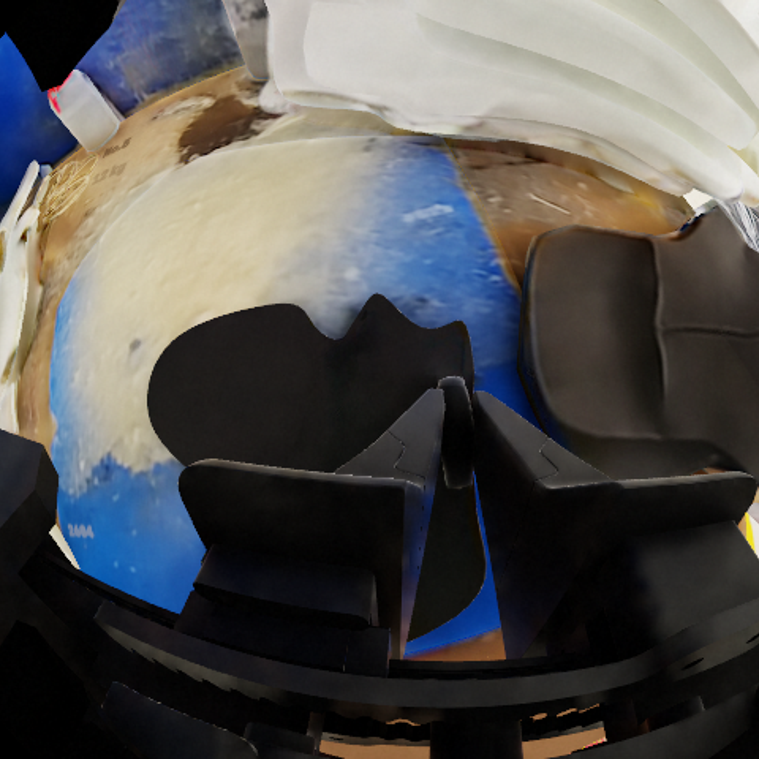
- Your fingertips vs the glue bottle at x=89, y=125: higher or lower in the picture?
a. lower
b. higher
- a
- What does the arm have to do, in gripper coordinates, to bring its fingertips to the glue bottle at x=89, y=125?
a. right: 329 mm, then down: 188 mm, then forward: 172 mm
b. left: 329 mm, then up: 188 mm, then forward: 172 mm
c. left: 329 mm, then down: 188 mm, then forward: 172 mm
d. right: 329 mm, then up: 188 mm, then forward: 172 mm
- b
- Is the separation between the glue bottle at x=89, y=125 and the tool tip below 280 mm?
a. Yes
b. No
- b
